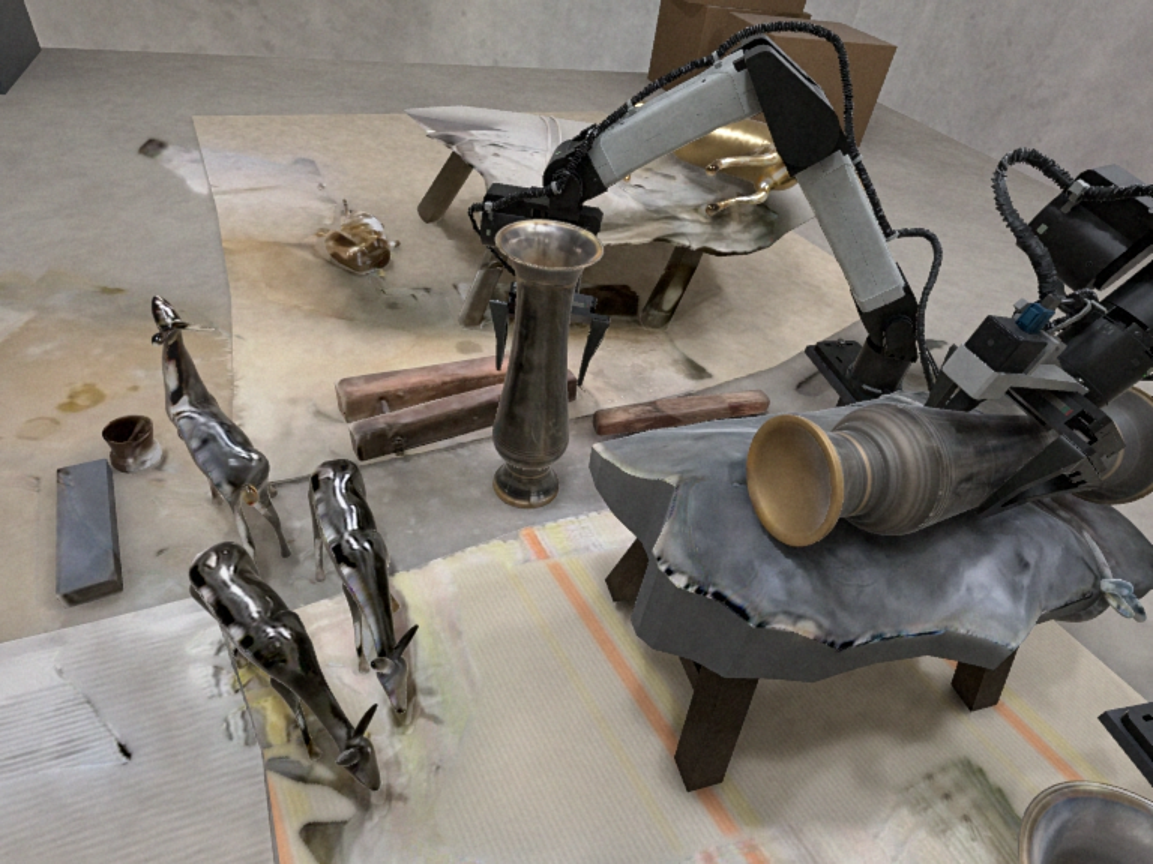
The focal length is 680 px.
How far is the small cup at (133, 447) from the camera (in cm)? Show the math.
Physical span ≈ 7.1 cm
Edge pixels: (122, 415), (141, 470)
Span in the image = √((141 − 122)² + (470 − 415)²) = 58 px
Depth = focal length × physical span ÷ span in the image = 680 × 7.1 ÷ 58 = 83.2 cm
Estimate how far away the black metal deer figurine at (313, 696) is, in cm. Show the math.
Physical span ≈ 23.3 cm
Edge pixels: (195, 557), (379, 773)
Span in the image = √((379 − 195)² + (773 − 557)²) = 284 px
Depth = focal length × physical span ÷ span in the image = 680 × 23.3 ÷ 284 = 55.8 cm
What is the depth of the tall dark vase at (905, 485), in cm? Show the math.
Physical span ≈ 8.8 cm
Edge pixels: (896, 403), (911, 532)
Span in the image = √((911 − 896)² + (532 − 403)²) = 130 px
Depth = focal length × physical span ÷ span in the image = 680 × 8.8 ÷ 130 = 46.0 cm
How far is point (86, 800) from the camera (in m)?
0.551
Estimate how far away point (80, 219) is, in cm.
127.2
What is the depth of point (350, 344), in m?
1.065
